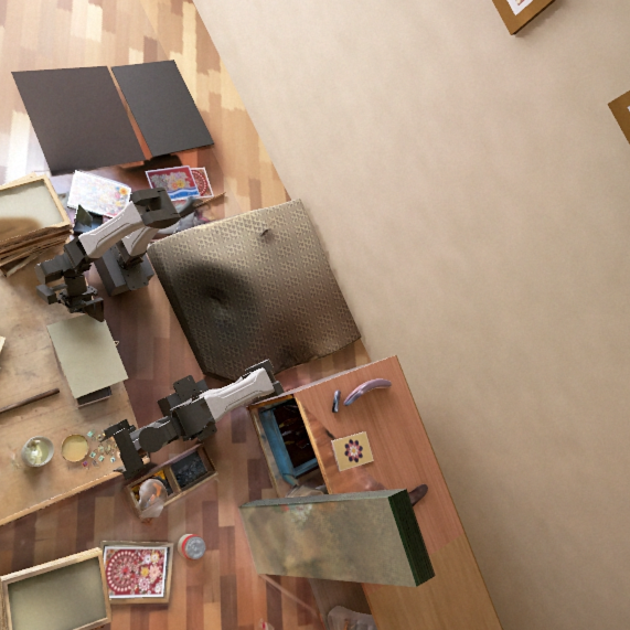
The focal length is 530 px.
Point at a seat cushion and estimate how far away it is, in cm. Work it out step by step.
Location: (270, 285)
Endpoints: (221, 219), (286, 369)
Apparent size = √((286 - 221)² + (369 - 219)²) = 163 px
Physical size ≈ 59.7 cm
Distance = focal length · physical size / apparent size = 530 · 59.7 / 163 = 194.1 cm
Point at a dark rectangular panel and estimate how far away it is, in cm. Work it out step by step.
Location: (68, 113)
Endpoints: (59, 68), (99, 167)
Apparent size = √((99 - 59)² + (167 - 68)²) = 107 px
Physical size ≈ 40.4 cm
Distance = focal length · physical size / apparent size = 530 · 40.4 / 107 = 200.1 cm
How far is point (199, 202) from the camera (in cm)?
201.6
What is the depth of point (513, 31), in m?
1.300
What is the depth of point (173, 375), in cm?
178.4
